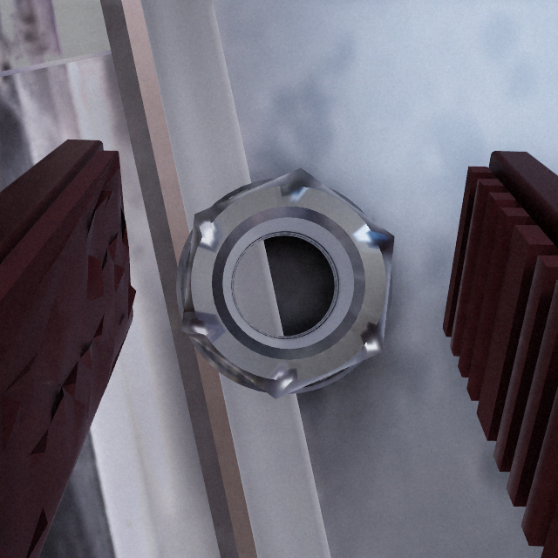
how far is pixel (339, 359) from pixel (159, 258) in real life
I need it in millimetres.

Estimated: 372 mm.

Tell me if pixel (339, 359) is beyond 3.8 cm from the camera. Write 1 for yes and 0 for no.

1

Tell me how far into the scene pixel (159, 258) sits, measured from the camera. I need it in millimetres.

The camera is 438 mm from pixel (159, 258).

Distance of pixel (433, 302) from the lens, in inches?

Its depth is about 4.0 in.

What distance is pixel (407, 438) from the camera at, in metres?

Roughly 0.102 m.

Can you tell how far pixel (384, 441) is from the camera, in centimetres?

Pixel (384, 441) sits about 10.2 cm away.

